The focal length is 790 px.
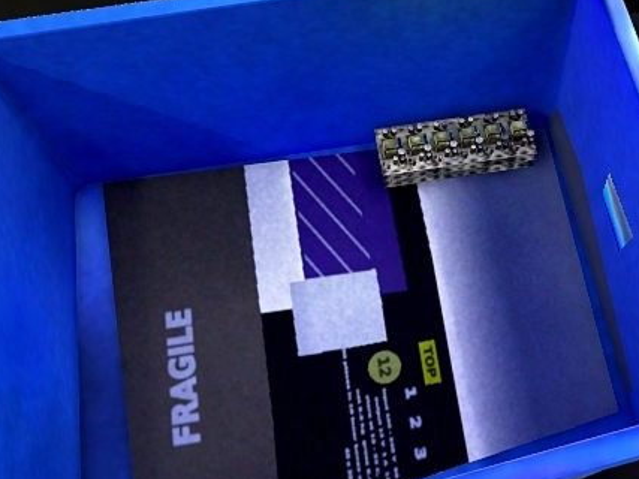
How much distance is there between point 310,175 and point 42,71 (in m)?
0.36

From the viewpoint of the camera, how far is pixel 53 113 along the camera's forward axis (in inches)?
35.79

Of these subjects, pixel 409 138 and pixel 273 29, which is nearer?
pixel 273 29

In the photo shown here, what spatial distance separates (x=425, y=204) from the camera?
1032 millimetres

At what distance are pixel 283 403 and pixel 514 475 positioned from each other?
16.06 inches

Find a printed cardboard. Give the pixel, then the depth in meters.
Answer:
[406,325], 0.973 meters

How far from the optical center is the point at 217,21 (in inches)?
31.34

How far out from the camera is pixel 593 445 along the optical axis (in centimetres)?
58.8

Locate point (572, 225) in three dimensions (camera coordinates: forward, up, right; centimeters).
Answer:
(101.1, 1.8, 33.0)

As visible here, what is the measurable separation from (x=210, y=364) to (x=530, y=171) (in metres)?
0.48

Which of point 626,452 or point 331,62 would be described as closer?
point 626,452

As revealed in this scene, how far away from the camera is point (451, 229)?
1016 mm

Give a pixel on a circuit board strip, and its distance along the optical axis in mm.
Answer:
(514, 129), 997 mm

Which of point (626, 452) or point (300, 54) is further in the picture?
point (300, 54)

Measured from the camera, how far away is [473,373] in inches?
37.24

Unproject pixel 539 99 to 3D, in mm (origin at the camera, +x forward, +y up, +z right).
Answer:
(1023, 186, 292)

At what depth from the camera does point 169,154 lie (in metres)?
1.03

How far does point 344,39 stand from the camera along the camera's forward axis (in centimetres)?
85.1

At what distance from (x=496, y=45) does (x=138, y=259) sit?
51.5 cm
